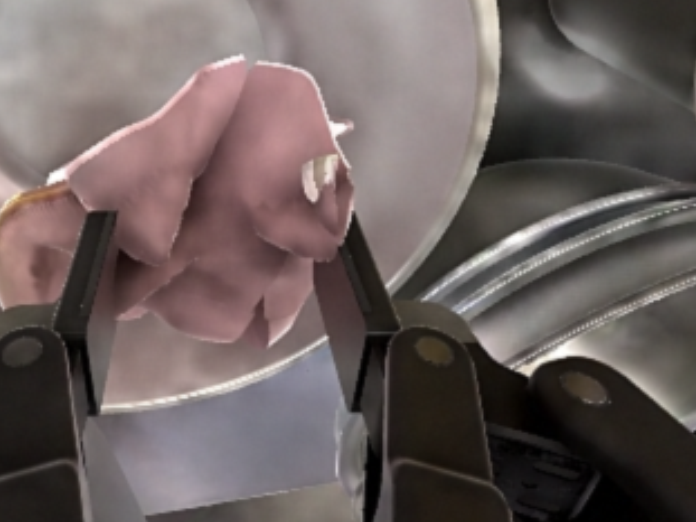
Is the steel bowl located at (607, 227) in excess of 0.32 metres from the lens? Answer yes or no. no
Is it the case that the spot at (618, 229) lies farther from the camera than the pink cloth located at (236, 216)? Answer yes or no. yes
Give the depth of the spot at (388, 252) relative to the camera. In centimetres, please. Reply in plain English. The spot at (388, 252) appears at a camera distance of 22.0 centimetres.
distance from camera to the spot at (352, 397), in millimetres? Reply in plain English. The camera sees the spot at (352, 397) at a depth of 102 millimetres.
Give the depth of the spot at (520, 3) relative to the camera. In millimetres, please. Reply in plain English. Along the camera's viewing axis, the spot at (520, 3) is 249 millimetres out.
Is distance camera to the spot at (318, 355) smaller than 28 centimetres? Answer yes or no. no
